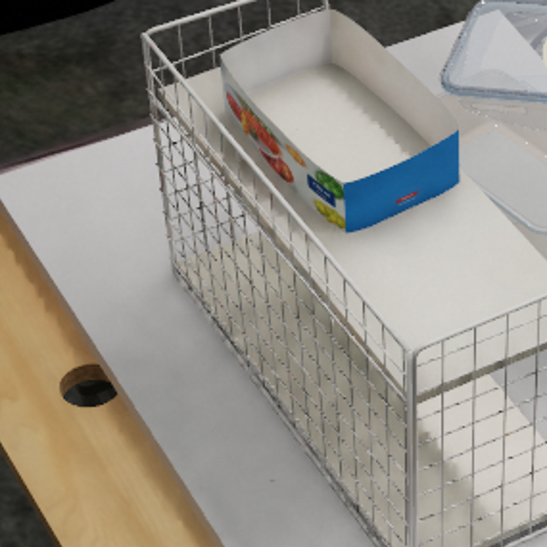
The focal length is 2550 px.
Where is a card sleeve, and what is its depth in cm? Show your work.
Location: (292, 48)
Edges: (280, 177), (398, 59)
Size in the image = sqrt((398 - 280)^2 + (177 - 59)^2) = 167 px
True size ≈ 12.8 cm
Distance from the camera = focal length * true size / size in the image = 2550 * 12.8 / 167 = 195.4 cm
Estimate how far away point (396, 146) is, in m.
1.913
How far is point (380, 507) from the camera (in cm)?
190.1
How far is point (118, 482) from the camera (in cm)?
195.6
